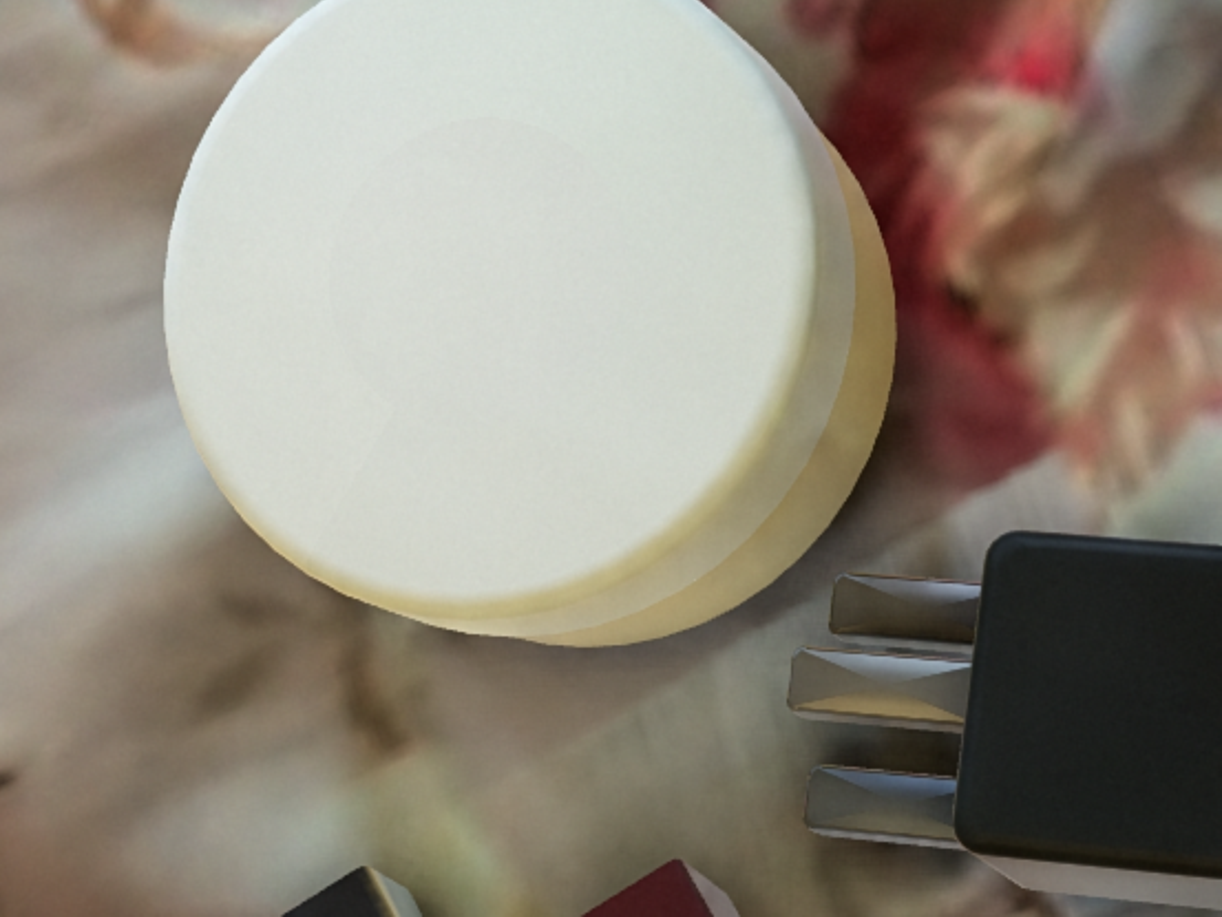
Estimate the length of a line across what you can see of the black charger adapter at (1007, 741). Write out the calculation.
Actual size ≈ 3.0 cm
Opposite edges: (998, 872), (1024, 530)
Apparent size = √((1024 - 998)² + (872 - 530)²) = 343 px
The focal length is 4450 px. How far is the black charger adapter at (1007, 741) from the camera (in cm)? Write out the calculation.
Depth = focal length · actual size / apparent size = 4450 · 3.0 / 343 = 38.9 cm
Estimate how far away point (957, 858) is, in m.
0.410
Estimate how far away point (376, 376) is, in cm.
39.7
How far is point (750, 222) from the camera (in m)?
0.387
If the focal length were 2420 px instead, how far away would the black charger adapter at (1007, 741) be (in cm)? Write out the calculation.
Depth = focal length · actual size / apparent size = 2420 · 3.0 / 343 = 21.2 cm
